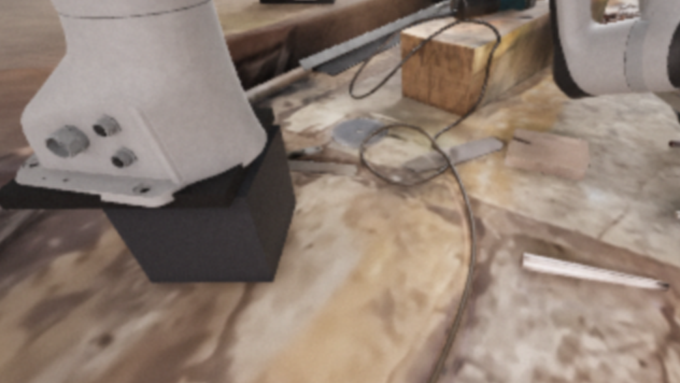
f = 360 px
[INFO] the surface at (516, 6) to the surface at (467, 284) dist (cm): 68.7
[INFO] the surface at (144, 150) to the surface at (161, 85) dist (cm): 6.0
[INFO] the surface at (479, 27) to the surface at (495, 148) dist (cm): 29.4
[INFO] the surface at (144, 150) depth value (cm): 32.7
